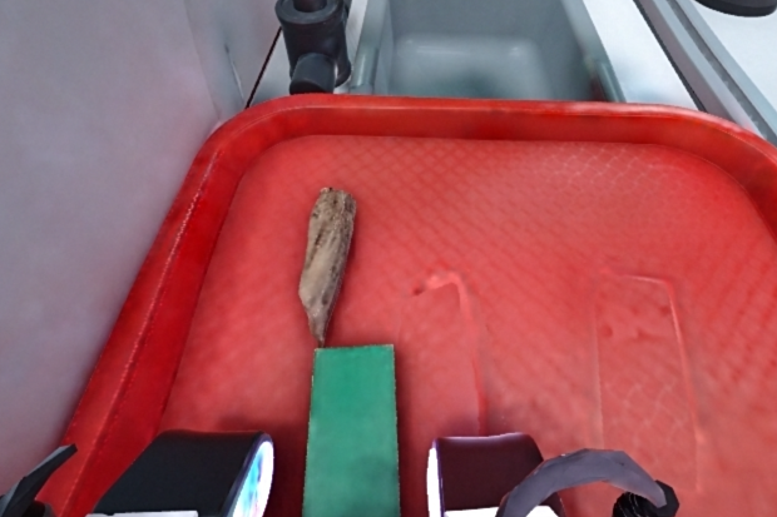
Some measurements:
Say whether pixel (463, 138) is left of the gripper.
No.
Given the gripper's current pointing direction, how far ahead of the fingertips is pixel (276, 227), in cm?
7.6 centimetres.
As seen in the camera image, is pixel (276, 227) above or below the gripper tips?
Above.
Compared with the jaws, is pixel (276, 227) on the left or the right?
Left.
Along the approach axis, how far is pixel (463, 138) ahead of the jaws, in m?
0.119 metres.
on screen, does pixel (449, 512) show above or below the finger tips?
Below.
